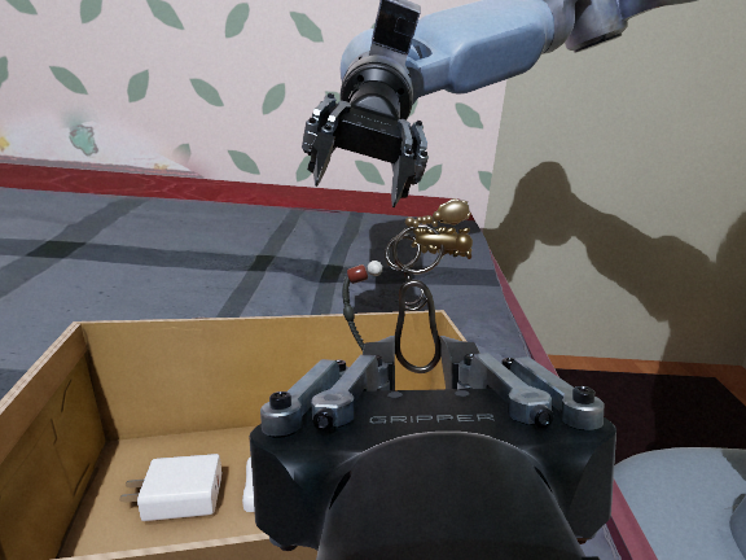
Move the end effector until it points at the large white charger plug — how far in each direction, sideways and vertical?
left by 16.7 cm, then down by 13.3 cm

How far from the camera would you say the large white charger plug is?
32.8 cm

